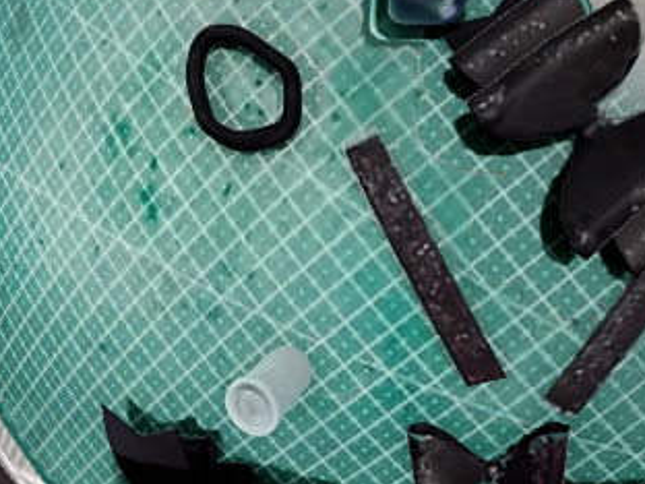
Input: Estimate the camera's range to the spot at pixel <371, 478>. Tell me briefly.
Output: Around 171 mm.
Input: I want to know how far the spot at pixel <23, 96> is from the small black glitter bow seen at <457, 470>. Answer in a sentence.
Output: I get 210 mm.
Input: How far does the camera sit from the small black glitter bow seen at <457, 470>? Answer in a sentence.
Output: It's 155 mm away.
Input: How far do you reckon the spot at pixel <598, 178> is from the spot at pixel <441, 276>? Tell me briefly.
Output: About 51 mm, straight-line.
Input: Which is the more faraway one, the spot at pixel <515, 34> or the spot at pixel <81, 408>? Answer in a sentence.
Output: My answer is the spot at pixel <81, 408>.
